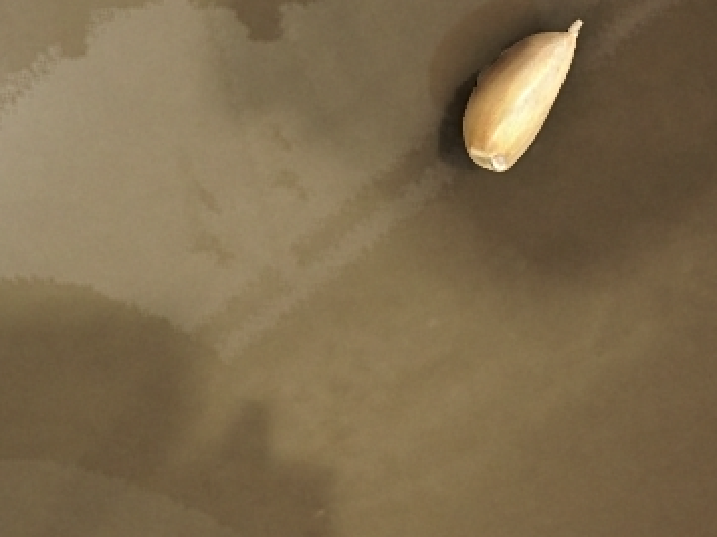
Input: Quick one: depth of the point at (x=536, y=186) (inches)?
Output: 10.2
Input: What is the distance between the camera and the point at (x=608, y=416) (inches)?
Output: 11.5
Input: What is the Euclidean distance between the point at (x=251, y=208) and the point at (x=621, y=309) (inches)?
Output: 3.4
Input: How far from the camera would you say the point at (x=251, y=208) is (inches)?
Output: 9.8
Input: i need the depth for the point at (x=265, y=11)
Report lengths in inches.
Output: 9.0
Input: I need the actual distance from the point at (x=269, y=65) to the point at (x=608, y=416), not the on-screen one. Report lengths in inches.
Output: 4.7
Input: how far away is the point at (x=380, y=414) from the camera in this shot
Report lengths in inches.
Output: 11.0
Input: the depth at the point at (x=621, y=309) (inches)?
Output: 10.9
